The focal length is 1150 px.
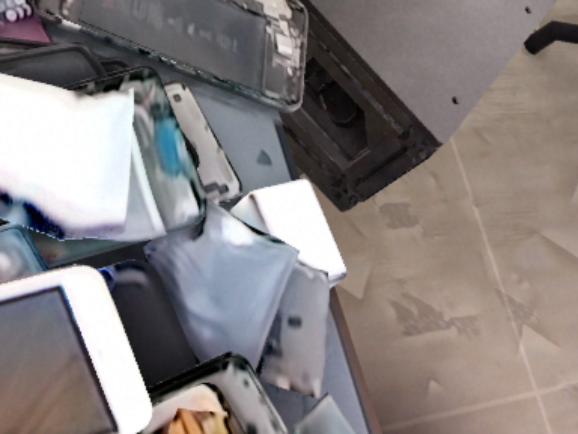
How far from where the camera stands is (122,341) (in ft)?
1.512

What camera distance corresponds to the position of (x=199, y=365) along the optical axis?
49.4 centimetres

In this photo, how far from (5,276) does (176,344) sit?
8.2cm

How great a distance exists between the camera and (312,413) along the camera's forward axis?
0.520 metres

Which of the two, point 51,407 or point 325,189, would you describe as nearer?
point 51,407

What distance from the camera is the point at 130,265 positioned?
1.666 ft

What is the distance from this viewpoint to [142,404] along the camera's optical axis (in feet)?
1.491

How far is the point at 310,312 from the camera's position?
0.557 m

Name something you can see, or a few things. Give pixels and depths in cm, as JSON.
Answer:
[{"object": "folded white paper", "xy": [23, 152], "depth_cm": 48.4}]

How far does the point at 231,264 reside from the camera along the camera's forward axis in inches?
21.37

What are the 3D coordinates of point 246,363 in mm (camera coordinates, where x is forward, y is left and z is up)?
(505, 19, -64)

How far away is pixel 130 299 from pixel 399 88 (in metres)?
0.703

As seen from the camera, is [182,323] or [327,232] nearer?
[182,323]

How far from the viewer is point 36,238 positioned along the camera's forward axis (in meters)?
0.488

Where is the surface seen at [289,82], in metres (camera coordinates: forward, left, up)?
(0.634, 0.000, 0.074)

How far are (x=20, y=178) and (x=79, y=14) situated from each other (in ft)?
0.417

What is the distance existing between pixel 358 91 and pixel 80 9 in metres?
0.626

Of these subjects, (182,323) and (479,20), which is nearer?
(182,323)
